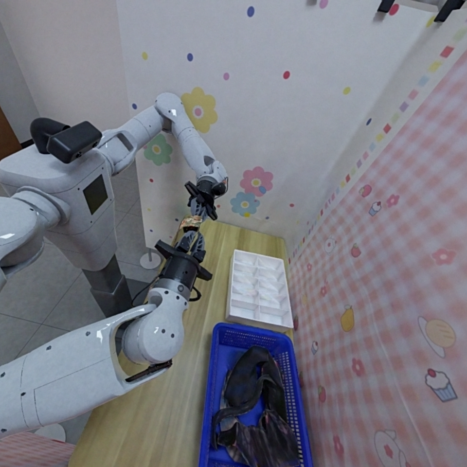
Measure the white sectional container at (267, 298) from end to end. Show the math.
Physical size ≈ 32.9 cm
Edge pixels: (259, 327), (265, 255)
Size in pixels = √((265 − 259)² + (327 − 255)²) = 72 px
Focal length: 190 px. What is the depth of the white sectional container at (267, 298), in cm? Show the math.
Distance = focal length × physical size ÷ size in pixels = 190 × 32.9 ÷ 72 = 86.8 cm
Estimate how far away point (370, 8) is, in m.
0.526
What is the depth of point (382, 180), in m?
0.532
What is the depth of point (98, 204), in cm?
56.3
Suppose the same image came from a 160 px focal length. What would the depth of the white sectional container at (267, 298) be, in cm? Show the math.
Distance = focal length × physical size ÷ size in pixels = 160 × 32.9 ÷ 72 = 73.1 cm
